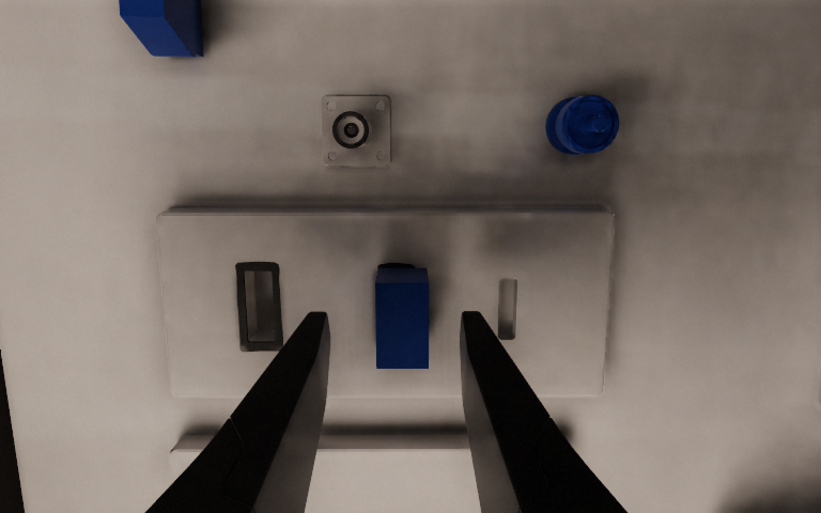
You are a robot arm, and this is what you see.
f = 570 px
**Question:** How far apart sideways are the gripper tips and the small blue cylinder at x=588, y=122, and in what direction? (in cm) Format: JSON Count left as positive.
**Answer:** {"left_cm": -4.4}

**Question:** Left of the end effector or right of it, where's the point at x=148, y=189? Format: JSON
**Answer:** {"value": "left"}

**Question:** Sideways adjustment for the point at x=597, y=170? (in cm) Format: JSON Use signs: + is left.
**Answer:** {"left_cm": -5.3}

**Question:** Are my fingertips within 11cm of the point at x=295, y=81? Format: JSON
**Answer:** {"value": true}

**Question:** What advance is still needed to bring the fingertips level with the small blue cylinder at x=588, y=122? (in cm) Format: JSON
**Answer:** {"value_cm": 2.8}

